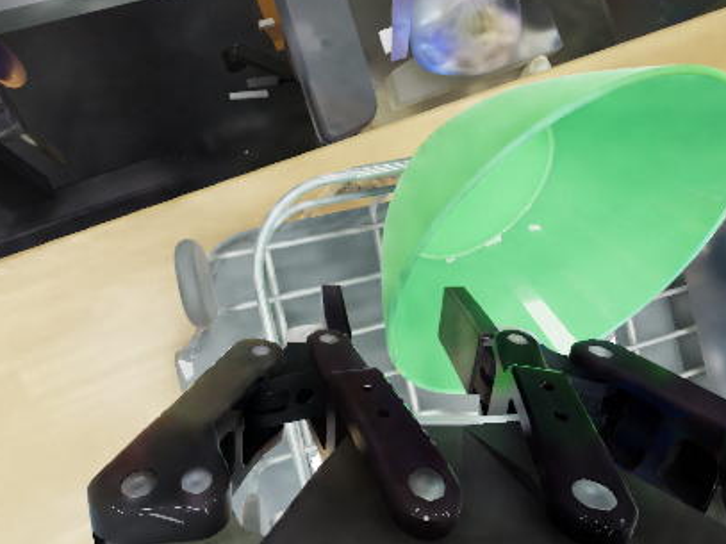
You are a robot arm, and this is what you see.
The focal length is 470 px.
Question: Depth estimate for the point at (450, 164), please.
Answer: Relative to the camera, the point at (450, 164) sits at a depth of 6.4 in.

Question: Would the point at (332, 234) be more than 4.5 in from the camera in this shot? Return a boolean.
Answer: true

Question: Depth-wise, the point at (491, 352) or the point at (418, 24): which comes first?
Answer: Of the point at (491, 352) and the point at (418, 24), nearest the camera position is the point at (491, 352).

